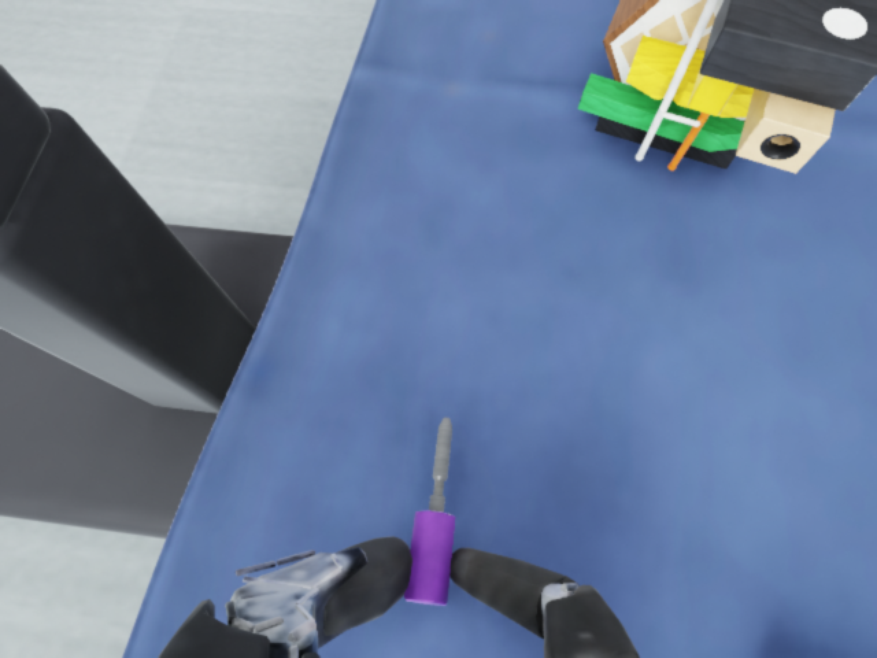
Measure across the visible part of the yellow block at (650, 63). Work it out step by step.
Actual span ≈ 1.7 cm
Endpoints: (634, 56), (674, 74)
Span in pixels = √((674 − 634)² + (74 − 56)²) = 44 px
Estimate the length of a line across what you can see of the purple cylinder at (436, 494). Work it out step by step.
Actual span ≈ 5.8 cm
Endpoints: (425, 604), (444, 418)
Span in pixels = √((444 − 425)² + (604 − 418)²) = 187 px
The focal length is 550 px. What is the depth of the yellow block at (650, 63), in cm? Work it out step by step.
Depth = focal length × actual span ÷ span in pixels = 550 × 1.7 ÷ 44 = 21.2 cm
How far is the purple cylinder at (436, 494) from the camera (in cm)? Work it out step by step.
Depth = focal length × actual span ÷ span in pixels = 550 × 5.8 ÷ 187 = 17.1 cm
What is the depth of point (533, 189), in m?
0.267
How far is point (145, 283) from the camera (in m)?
0.583
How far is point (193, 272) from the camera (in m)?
0.677
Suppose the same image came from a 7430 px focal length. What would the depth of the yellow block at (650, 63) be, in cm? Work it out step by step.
Depth = focal length × actual span ÷ span in pixels = 7430 × 1.7 ÷ 44 = 287.1 cm
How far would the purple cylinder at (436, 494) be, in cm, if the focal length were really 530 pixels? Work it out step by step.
Depth = focal length × actual span ÷ span in pixels = 530 × 5.8 ÷ 187 = 16.4 cm
